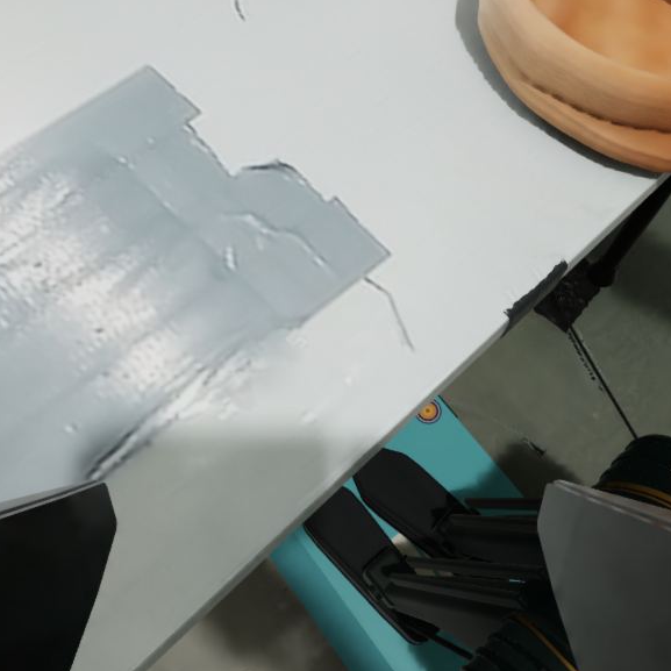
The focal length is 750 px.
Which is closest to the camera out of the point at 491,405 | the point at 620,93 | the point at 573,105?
the point at 620,93

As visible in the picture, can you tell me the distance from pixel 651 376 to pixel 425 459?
401 mm

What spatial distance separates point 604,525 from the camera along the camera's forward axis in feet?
0.326

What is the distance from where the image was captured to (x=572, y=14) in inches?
17.11

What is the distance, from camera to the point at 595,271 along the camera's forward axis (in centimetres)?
125.3

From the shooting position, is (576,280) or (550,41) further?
(576,280)

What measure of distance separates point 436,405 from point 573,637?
1.059 m

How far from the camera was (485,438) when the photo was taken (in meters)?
1.160

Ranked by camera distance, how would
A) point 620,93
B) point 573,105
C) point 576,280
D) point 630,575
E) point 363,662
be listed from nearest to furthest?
point 630,575, point 620,93, point 573,105, point 363,662, point 576,280

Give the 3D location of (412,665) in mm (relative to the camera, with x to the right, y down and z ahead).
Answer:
(103, 444, 1014)

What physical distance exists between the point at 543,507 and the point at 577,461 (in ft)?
3.561

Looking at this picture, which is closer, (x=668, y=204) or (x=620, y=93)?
(x=620, y=93)

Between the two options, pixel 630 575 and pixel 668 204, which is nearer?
pixel 630 575

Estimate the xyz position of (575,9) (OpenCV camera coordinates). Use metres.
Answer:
(0.140, -0.190, 0.436)

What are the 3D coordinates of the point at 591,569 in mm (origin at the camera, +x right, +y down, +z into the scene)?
(36, 33, 105)

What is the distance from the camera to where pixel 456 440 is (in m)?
1.141

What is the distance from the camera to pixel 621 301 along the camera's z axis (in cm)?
125.9

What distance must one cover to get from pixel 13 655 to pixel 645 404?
1.216 meters

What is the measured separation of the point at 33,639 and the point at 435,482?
1003 mm

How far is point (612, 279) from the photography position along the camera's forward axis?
49.47 inches

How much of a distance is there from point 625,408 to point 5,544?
3.946 ft

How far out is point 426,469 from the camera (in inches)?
44.19

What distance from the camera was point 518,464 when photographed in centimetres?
114.4
